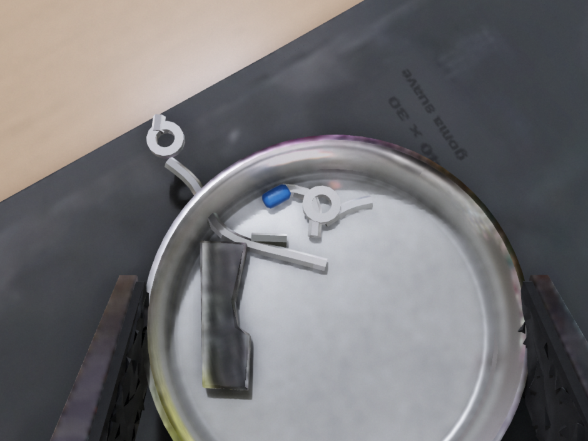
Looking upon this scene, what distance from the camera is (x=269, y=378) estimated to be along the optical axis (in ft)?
0.56

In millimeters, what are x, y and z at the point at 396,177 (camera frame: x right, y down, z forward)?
(27, -11, 178)

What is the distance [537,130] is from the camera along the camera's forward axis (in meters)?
0.21

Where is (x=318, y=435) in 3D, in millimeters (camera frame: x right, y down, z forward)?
(6, 52, 166)

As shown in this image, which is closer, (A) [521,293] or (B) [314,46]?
(A) [521,293]

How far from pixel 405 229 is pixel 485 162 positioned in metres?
0.04

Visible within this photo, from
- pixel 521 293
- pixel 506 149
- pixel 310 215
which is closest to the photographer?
pixel 521 293

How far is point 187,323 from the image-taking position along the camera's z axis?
17.2 centimetres

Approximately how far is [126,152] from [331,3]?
0.08 m

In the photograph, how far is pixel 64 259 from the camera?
0.20 m

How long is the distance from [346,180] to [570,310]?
7.4 cm

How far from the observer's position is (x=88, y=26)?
0.22 metres

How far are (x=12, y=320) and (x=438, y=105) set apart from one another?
5.50 inches

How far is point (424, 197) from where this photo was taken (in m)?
0.18

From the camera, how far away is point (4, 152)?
209mm

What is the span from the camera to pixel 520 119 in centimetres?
20.7

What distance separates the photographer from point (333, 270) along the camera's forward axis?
0.18 metres

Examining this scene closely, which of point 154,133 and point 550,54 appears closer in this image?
point 154,133

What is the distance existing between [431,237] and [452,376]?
0.04 meters

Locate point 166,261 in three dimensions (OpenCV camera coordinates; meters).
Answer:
(-0.030, 0.010, 0.161)

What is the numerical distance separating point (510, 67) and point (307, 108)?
0.06 meters

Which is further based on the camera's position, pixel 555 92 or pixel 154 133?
pixel 555 92

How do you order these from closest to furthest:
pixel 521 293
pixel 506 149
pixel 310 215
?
1. pixel 521 293
2. pixel 310 215
3. pixel 506 149
